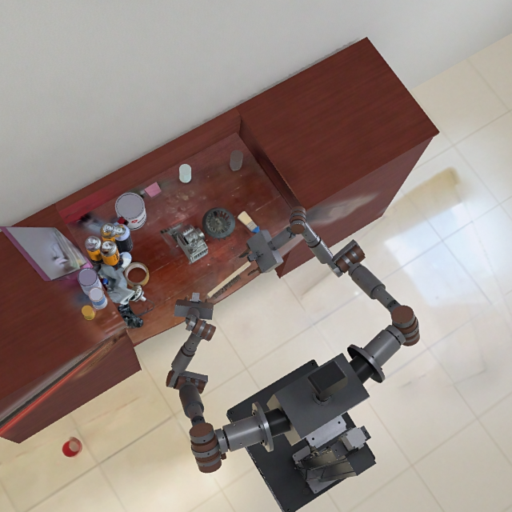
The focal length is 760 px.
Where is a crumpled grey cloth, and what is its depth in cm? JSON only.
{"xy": [120, 290], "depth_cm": 298.2}
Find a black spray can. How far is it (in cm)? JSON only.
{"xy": [124, 233], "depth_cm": 294.3}
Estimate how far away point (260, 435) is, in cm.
263.4
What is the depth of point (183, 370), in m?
2.862
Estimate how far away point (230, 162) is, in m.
3.230
